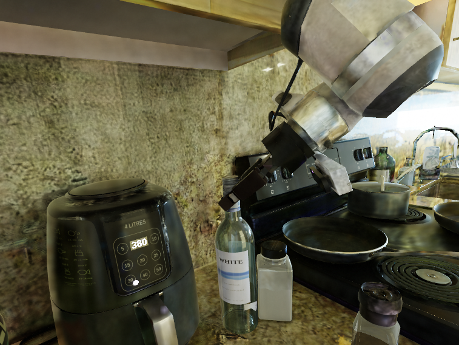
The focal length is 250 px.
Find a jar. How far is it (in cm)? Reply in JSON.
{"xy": [273, 274], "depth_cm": 52.6}
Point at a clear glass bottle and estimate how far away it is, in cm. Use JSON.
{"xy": [241, 306], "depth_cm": 47.4}
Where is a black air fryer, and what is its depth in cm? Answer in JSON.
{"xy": [134, 243], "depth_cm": 37.7}
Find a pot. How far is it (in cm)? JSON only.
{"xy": [364, 204], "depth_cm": 93.4}
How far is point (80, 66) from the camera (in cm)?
53.3
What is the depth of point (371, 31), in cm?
24.8
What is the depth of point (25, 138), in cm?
50.1
